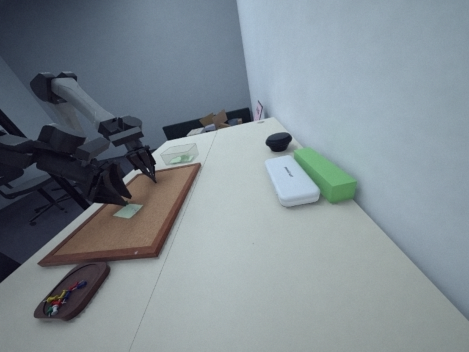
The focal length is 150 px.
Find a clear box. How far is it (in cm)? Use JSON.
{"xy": [170, 156], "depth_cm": 70.0}
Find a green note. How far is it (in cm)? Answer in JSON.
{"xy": [125, 213], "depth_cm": 44.7}
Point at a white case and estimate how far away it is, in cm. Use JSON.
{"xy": [297, 184], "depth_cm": 36.5}
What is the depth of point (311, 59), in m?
0.425
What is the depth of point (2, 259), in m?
0.429
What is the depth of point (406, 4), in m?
0.183
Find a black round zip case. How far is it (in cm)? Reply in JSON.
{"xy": [277, 143], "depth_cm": 55.8}
